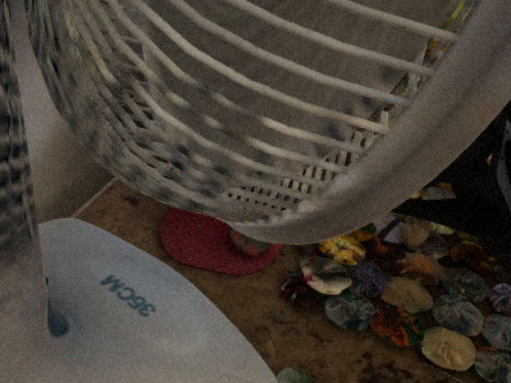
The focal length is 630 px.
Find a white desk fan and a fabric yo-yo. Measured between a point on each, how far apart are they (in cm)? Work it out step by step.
White desk fan: pixel (269, 47), depth ~ 25.1 cm
Fabric yo-yo: pixel (410, 230), depth ~ 51.1 cm
Difference in the image plane ~ 17.8 cm
Depth difference = 51.1 - 25.1 = 26.0 cm
Distance = sqrt(difference in the image plane**2 + depth difference**2) = sqrt(17.8**2 + 26.0**2) = 31.5 cm
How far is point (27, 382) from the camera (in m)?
0.332
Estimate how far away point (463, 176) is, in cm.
45.2
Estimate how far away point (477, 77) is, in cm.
17.0
